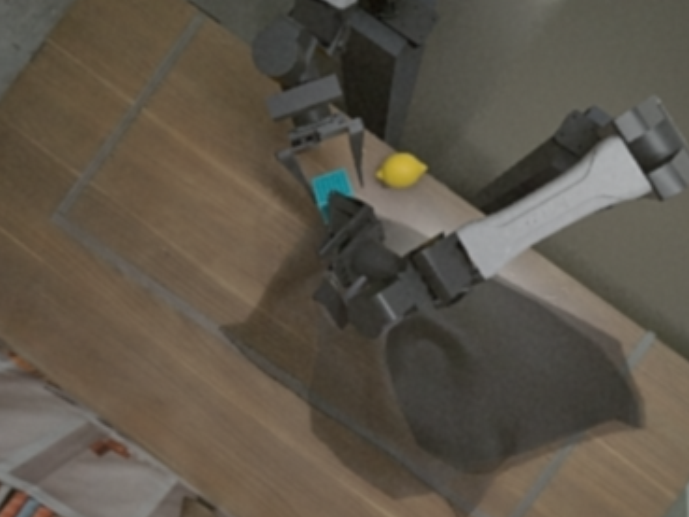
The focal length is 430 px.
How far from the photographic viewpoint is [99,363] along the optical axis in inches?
32.87

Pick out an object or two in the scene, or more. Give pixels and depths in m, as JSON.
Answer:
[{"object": "yellow lemon", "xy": [398, 167], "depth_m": 0.766}]

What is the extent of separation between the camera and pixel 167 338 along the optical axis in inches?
32.72

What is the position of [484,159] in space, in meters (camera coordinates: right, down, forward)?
(0.550, -0.382, 1.687)

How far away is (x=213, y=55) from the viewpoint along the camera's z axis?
0.852 meters

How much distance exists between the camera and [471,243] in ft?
1.561

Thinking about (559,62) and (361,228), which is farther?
(559,62)

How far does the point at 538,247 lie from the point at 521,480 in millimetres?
1074

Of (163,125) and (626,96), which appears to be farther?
(626,96)

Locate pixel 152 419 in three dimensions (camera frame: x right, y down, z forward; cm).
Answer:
(-36.2, 30.6, 82.5)

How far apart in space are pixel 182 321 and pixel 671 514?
1.682 meters

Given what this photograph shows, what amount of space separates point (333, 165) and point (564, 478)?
73.1 centimetres

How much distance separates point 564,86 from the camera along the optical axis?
1.685 meters

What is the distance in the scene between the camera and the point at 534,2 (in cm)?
170.7

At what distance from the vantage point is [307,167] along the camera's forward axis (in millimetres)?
834

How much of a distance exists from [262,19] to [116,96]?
0.758 meters

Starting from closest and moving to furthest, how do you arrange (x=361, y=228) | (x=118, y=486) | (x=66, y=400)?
(x=361, y=228), (x=118, y=486), (x=66, y=400)

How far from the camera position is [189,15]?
33.78 inches
